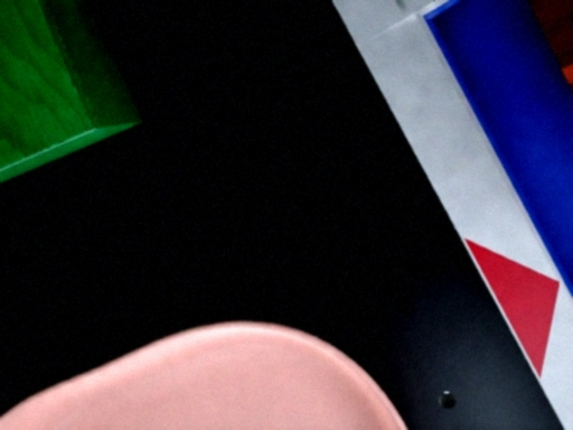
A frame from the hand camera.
**Checking: how far is the spot at pixel 415,354 from my camera right now?**
19 centimetres

**Checking: how far is the spot at pixel 15,5 from my camera right now?**
15 centimetres

**Checking: how far is the spot at pixel 509,157 from my camera right now?**
15 centimetres

**Checking: how far is the spot at pixel 571,243 from my camera right now?**
15 centimetres

